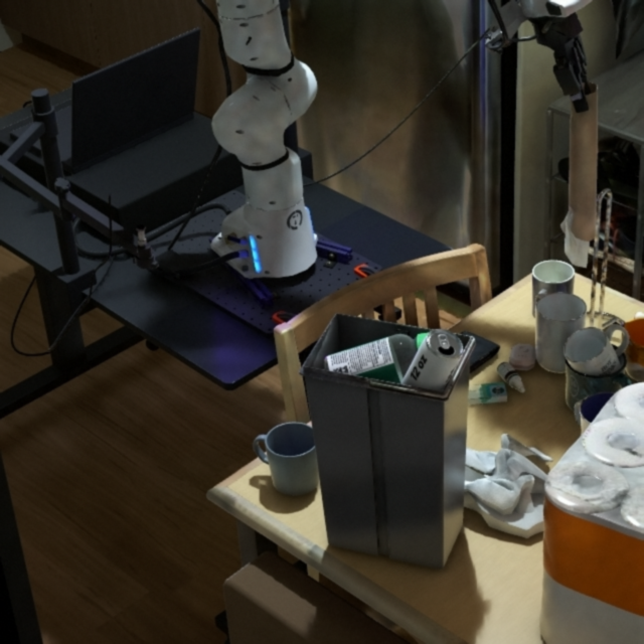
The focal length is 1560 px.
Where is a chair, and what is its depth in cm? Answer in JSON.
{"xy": [315, 318], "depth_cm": 281.0}
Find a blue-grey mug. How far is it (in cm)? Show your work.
Position in the image: (296, 451)
Edges: (280, 424), (290, 494)
Size in the image = √((290 − 280)² + (494 − 424)²) = 71 px
Physical size ≈ 11.6 cm
Depth = focal length × physical size / size in the image = 1560 × 11.6 / 71 = 254.9 cm
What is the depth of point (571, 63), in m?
2.45
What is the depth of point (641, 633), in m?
2.12
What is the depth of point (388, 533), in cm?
238.9
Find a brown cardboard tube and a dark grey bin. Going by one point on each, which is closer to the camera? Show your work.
Brown cardboard tube: at (586, 127), depth ≈ 253.6 cm
Dark grey bin: at (395, 472), depth ≈ 230.6 cm
Comparison: 230.6 < 253.6
Answer: dark grey bin
